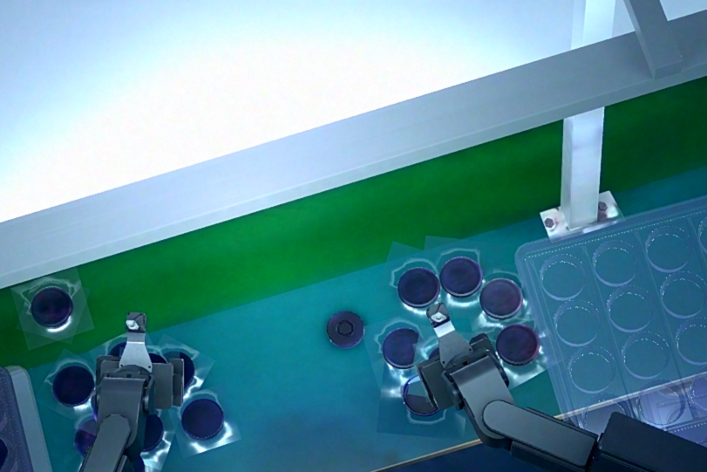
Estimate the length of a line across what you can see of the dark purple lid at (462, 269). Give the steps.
True size ≈ 12.1 cm
Endpoints: (457, 317), (466, 240)
Size in pixels = √((466 - 457)² + (317 - 240)²) = 78 px
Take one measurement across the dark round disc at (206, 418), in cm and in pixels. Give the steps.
True size ≈ 8.9 cm
Endpoints: (174, 430), (232, 410)
Size in pixels = √((232 - 174)² + (430 - 410)²) = 61 px
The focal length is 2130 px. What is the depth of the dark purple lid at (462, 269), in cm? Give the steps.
Depth = focal length · true size / size in pixels = 2130 · 12.1 / 78 = 330.4 cm
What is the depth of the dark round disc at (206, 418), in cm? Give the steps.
Depth = focal length · true size / size in pixels = 2130 · 8.9 / 61 = 310.8 cm
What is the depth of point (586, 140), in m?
2.855
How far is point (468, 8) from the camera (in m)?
2.771
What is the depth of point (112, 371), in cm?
296.9
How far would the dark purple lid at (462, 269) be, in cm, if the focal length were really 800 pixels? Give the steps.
Depth = focal length · true size / size in pixels = 800 · 12.1 / 78 = 124.1 cm
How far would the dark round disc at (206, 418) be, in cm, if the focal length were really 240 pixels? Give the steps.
Depth = focal length · true size / size in pixels = 240 · 8.9 / 61 = 35.0 cm
